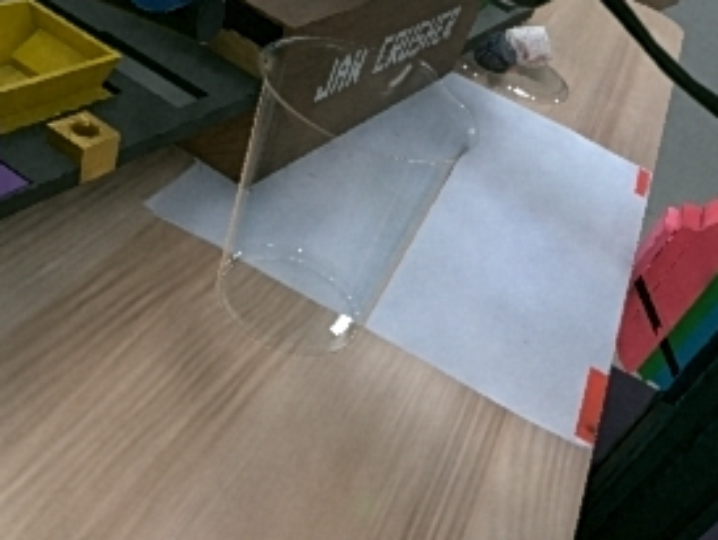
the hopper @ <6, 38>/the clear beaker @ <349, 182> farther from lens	the hopper
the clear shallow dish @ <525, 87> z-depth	60.4 cm
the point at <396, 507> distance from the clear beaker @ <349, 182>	10.7 cm
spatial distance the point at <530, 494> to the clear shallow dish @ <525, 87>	37.3 cm
